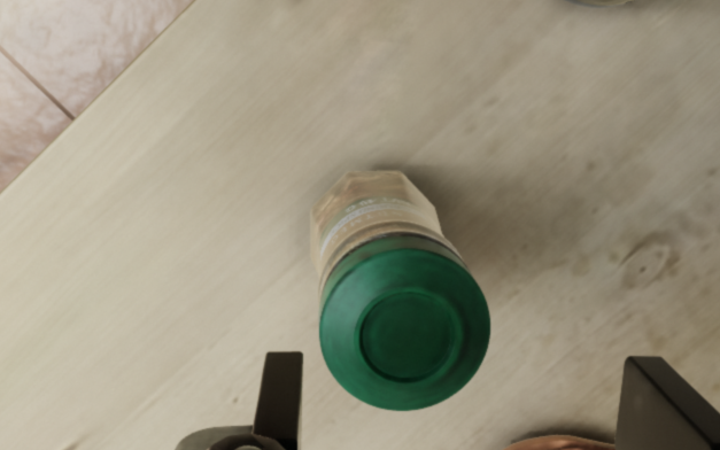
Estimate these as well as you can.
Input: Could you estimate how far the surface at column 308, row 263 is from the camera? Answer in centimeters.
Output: Roughly 30.7 cm from the viewpoint.
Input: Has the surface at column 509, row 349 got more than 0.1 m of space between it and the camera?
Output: Yes
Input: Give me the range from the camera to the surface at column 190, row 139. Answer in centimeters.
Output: 29.3 cm or so.
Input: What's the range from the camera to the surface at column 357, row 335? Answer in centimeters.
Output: Looks like 19.0 cm.
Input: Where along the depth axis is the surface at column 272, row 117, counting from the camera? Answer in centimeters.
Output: Its depth is about 29.3 cm.
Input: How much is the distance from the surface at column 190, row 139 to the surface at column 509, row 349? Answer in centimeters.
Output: The distance is about 14.6 cm.
